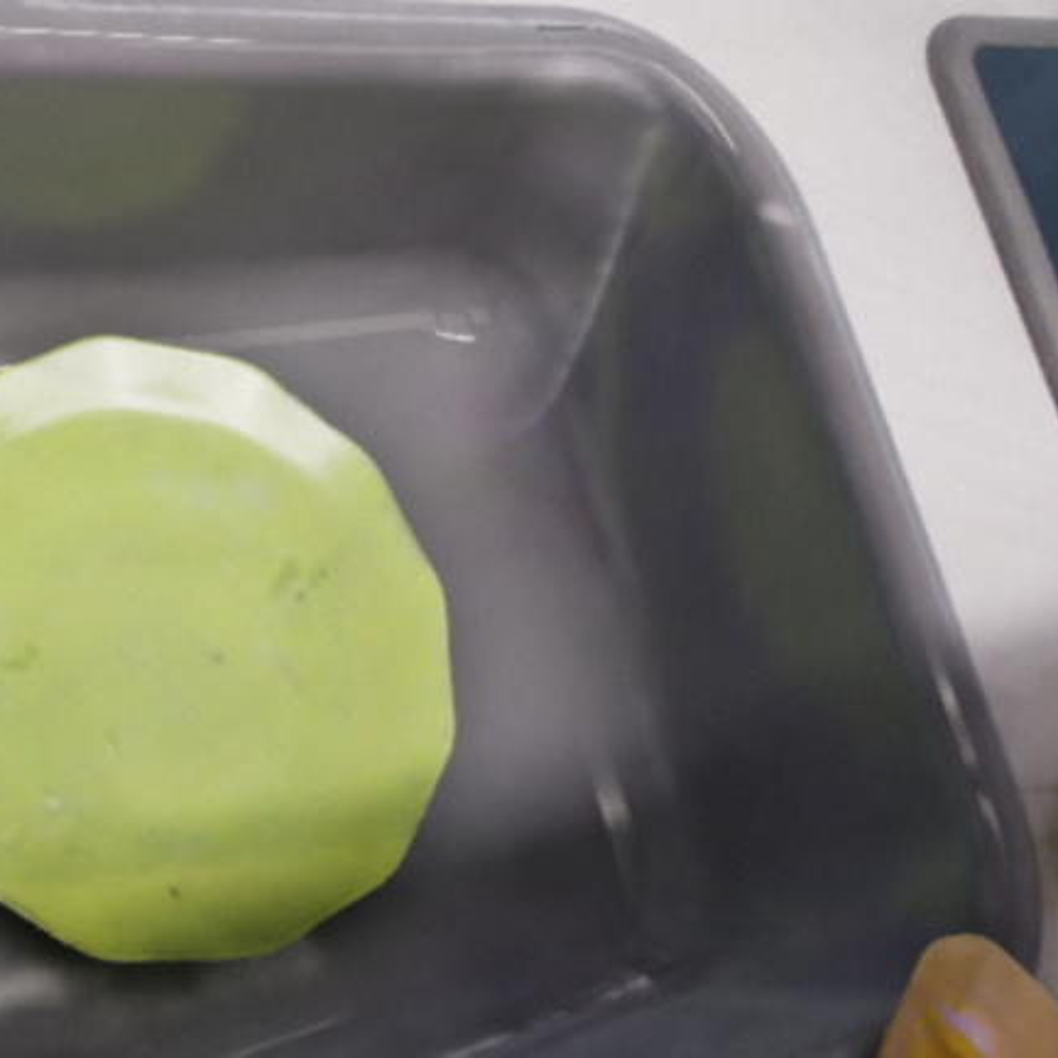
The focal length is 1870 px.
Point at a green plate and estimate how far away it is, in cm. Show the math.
Position in the image: (89, 735)
Edge pixels: (11, 367), (296, 937)
Span in the image = sqrt((296 - 11)^2 + (937 - 367)^2) = 637 px
True span ≈ 9.8 cm
Distance = focal length * true span / span in the image = 1870 * 9.8 / 637 = 28.8 cm
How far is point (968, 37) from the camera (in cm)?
36.1
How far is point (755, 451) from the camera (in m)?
0.32
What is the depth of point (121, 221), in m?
0.29
